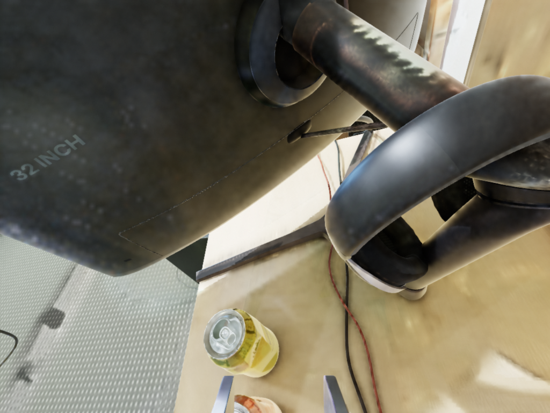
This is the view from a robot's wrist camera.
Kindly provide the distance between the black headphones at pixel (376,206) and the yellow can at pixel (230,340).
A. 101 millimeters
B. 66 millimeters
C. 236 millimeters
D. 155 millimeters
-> C. 236 millimeters
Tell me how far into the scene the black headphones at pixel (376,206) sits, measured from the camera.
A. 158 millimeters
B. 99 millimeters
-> A. 158 millimeters
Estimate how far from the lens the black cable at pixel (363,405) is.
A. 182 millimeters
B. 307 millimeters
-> B. 307 millimeters
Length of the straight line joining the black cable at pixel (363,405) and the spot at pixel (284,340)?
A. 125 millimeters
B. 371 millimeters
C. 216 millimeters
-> A. 125 millimeters
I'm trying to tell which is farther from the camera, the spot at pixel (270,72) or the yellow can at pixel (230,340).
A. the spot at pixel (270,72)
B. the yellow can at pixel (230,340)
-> B. the yellow can at pixel (230,340)
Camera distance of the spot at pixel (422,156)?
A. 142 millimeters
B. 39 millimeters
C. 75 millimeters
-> A. 142 millimeters
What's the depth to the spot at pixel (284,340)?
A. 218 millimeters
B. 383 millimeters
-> B. 383 millimeters
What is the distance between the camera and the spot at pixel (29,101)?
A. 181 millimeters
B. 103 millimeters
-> A. 181 millimeters
